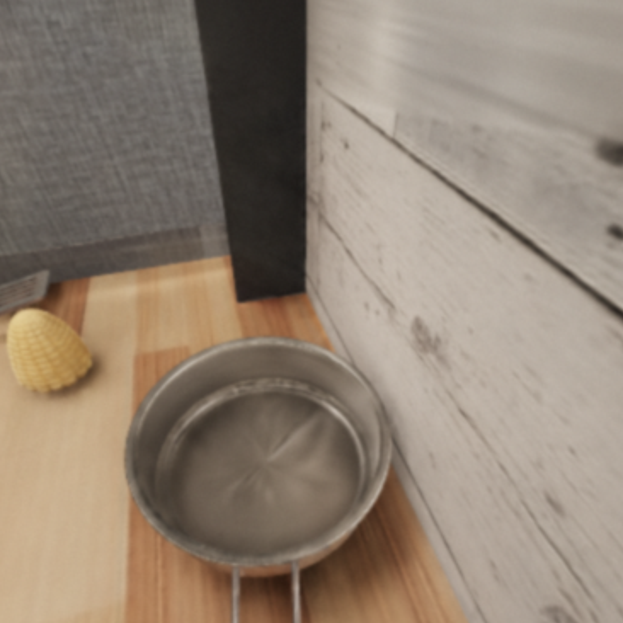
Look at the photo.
**So how far away from us is the yellow corn seen at <40, 332> in this picture in cm? Answer in a sentence.**
It's roughly 19.1 cm from the lens.

**How much distance separates the camera from the silver metal pan seen at <259, 465> in cm? Tell me briefly.**
17.1 cm.

**The point at <89, 445> is how far from the camera in cm? Answer in a sentence.**
I'd say 17.9 cm.

**Estimate depth: the point at <108, 421>. Answer in cm. Tell me briefly.**
19.0 cm from the camera.

**Which one is less deep in the scene, the point at <388, 610> or the point at <257, 392>? Tell me briefly.**
Looks like the point at <388, 610>.

**Identify whichever of the point at <91, 589> and the point at <137, 516> lies farther from the camera. Answer in a sentence.**
My answer is the point at <137, 516>.

